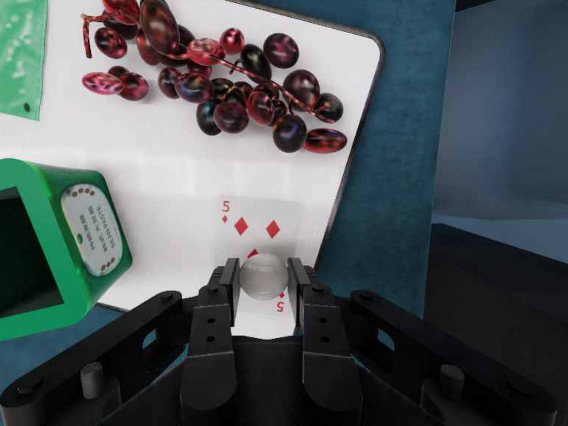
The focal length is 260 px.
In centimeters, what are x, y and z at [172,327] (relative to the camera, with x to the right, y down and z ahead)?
(-4.6, 4.6, 10.0)

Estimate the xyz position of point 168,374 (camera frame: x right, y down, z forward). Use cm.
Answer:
(-3.1, 4.3, 6.7)

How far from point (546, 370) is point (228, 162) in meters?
0.32

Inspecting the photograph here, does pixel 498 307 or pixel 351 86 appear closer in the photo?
pixel 351 86

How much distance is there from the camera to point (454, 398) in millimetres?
74

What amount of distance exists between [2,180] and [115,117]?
0.246 feet

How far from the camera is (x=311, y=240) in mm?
187

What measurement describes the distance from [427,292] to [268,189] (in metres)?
0.35

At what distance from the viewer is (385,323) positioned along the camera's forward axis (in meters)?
0.10

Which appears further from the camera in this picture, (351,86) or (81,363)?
(351,86)

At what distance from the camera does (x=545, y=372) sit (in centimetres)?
25.6

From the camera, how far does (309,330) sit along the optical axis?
79 mm

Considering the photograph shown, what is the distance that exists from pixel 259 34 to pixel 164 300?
6.30 inches

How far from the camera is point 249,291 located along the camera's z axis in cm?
15.3

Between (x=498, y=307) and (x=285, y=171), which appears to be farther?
(x=498, y=307)

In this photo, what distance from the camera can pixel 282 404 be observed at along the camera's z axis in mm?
61

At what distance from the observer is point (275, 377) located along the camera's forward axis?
0.225 ft

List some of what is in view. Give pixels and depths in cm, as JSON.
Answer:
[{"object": "white disc", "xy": [265, 278], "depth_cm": 15.1}, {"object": "dark red grapes", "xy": [227, 115], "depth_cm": 12.7}, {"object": "green tub", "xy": [56, 257], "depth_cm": 11.2}]
